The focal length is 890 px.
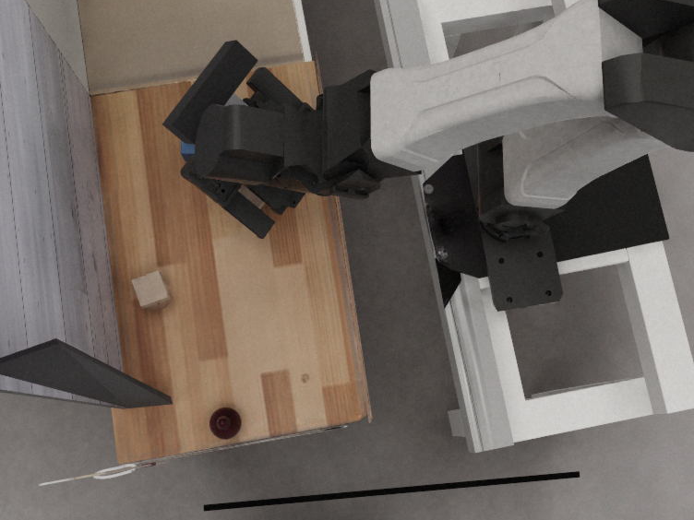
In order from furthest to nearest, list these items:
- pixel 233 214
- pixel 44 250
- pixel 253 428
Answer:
pixel 253 428 > pixel 233 214 > pixel 44 250

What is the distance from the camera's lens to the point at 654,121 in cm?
51.8

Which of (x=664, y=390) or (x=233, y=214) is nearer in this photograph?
(x=233, y=214)

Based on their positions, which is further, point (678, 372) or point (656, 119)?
point (678, 372)

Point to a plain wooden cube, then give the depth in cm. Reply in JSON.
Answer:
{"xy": [143, 287], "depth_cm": 87.5}

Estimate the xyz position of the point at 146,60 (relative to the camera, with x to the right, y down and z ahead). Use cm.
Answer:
(-21.6, -21.5, 96.7)

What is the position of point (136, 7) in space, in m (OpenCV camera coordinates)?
(-0.229, -0.274, 0.978)

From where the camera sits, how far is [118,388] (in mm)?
737

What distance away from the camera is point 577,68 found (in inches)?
20.47

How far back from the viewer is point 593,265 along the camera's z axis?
0.920 meters

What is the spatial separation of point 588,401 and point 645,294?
12.7cm

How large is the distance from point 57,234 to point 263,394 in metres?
0.277

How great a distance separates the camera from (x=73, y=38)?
923 mm

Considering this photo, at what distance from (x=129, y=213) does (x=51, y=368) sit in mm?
379

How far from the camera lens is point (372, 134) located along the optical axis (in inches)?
24.72

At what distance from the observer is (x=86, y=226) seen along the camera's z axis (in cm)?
83.6

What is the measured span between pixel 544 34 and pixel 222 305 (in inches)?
19.14

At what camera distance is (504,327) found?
94.6 cm
